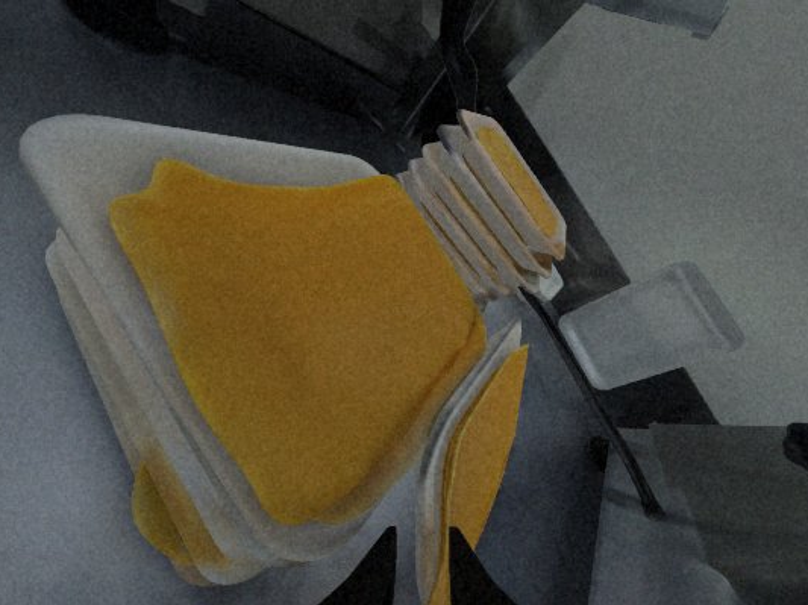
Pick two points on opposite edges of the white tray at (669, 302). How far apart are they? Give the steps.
True size ≈ 14.3 cm
Edge pixels: (629, 283), (669, 370)
Apparent size = √((669 − 629)² + (370 − 283)²) = 96 px
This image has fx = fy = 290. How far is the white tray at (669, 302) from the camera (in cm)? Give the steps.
Distance from the camera = focal length × true size / apparent size = 290 × 14.3 / 96 = 43.2 cm
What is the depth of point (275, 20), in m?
0.207
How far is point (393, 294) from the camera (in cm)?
13.3
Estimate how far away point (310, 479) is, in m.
0.069
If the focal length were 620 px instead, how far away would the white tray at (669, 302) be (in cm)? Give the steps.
Distance from the camera = focal length × true size / apparent size = 620 × 14.3 / 96 = 92.4 cm
